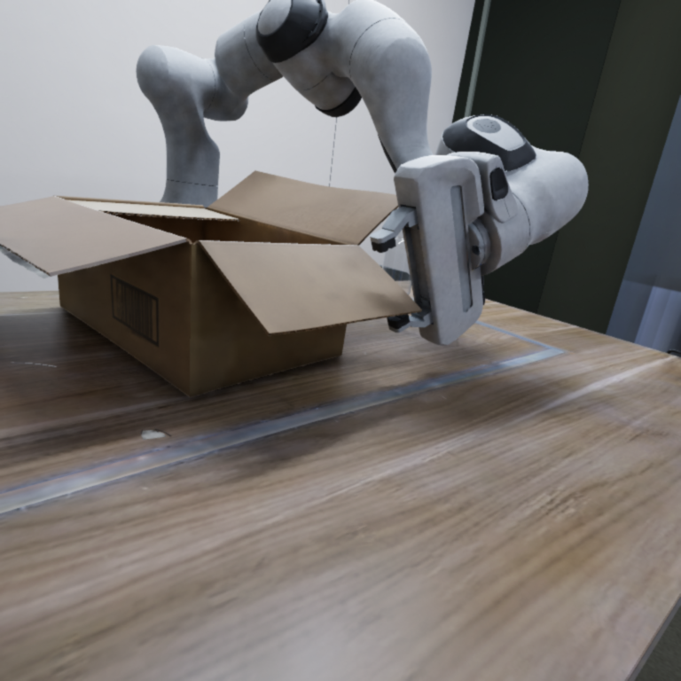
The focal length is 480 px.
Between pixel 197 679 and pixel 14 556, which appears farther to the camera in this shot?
pixel 14 556

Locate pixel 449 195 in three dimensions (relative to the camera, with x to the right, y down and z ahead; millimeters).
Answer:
(104, -139, 457)

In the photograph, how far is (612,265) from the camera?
6.260ft

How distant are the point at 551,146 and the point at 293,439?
2105 millimetres

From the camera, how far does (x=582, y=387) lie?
585 millimetres

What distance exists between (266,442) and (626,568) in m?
0.249

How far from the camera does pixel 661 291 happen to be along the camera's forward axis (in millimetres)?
1783

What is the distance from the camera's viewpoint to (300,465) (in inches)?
13.44

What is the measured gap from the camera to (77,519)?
10.34 inches

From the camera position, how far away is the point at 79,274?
0.547m

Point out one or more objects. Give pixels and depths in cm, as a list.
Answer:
- brown cardboard box (277, 241): 61.8 cm

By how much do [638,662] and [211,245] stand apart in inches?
14.52

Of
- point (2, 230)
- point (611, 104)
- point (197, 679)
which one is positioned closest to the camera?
point (197, 679)

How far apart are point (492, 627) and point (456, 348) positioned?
46.9 cm

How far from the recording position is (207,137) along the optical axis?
0.992 metres

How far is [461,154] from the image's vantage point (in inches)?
18.94

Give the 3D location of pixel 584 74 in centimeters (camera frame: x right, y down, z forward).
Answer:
(97.6, -106.5, 190.4)

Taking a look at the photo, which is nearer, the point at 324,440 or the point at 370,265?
the point at 324,440
